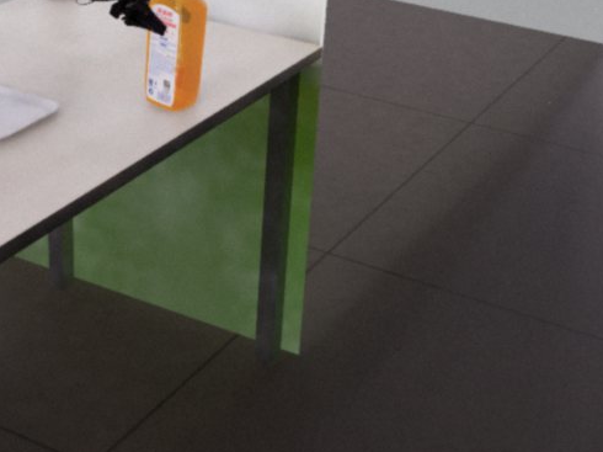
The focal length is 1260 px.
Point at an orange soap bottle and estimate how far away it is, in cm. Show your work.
Position in the image: (176, 83)
Edge pixels: (146, 47), (202, 50)
Size in the image = sqrt((202 - 146)^2 + (50 - 47)^2) = 56 px
Physical size: about 10.0 cm
Depth = focal length * physical size / size in the image = 1260 * 10.0 / 56 = 225.0 cm
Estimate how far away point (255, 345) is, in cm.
287.8
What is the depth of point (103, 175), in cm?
201.1
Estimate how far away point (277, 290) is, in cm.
279.2
